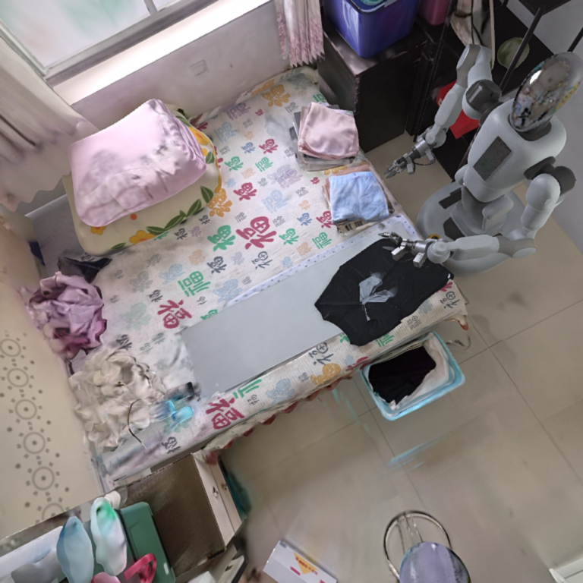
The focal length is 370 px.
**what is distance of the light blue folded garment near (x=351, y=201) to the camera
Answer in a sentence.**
The depth is 1.99 m.

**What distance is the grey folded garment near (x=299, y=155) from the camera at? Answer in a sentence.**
The camera is 2.20 m from the grey folded garment near (x=299, y=155).

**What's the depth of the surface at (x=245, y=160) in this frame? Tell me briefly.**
Close to 2.27 m.

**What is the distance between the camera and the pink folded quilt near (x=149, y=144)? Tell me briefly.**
Roughly 1.90 m from the viewpoint.

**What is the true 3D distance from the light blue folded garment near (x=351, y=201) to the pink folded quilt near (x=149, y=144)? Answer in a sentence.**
It's about 1.09 m.

